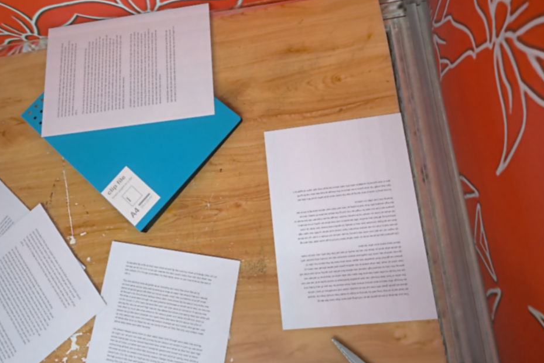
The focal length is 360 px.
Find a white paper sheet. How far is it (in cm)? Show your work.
Pixel: (364, 250)
Edges: (332, 122), (360, 324)
Size in the image = √((360 − 332)² + (324 − 122)²) = 204 px
Physical size ≈ 29.6 cm
Distance from the camera = focal length × physical size / size in the image = 360 × 29.6 / 204 = 52.2 cm
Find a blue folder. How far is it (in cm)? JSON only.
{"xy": [147, 176], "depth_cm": 56.3}
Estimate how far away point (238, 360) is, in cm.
51.0
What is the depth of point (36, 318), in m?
0.560
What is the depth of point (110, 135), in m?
0.588
